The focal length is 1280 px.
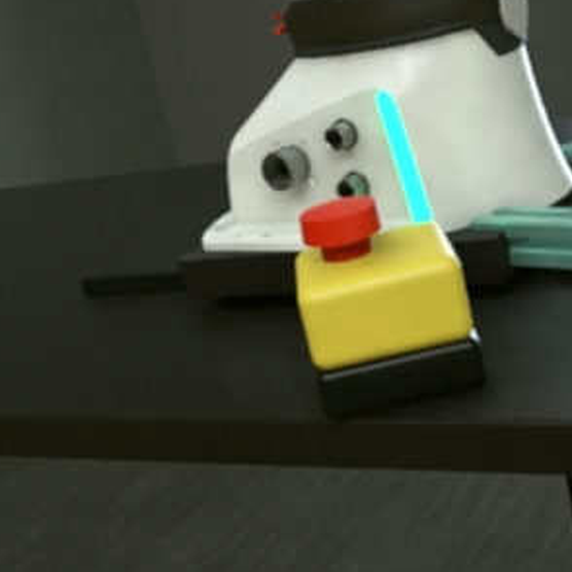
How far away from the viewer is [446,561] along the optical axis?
211.9 centimetres

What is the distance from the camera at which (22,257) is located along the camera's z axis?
1027mm

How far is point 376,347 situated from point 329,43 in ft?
0.681

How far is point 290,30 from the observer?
715 millimetres

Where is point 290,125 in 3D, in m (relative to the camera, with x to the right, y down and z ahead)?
(0.003, -0.091, 0.721)

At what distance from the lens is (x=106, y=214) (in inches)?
43.63

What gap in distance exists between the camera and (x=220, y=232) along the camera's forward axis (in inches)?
30.74

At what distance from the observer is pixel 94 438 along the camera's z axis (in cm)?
65.2

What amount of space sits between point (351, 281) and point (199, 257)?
0.720ft

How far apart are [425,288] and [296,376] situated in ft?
0.356

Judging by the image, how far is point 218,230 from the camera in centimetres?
79.8

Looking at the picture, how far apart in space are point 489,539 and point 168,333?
1.513 metres

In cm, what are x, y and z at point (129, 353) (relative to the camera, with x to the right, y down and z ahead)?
(-8.9, 3.8, 73.1)

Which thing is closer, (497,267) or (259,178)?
(497,267)

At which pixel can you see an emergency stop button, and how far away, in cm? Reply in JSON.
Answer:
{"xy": [393, 310], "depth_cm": 55.3}

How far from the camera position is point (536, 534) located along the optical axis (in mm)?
2134
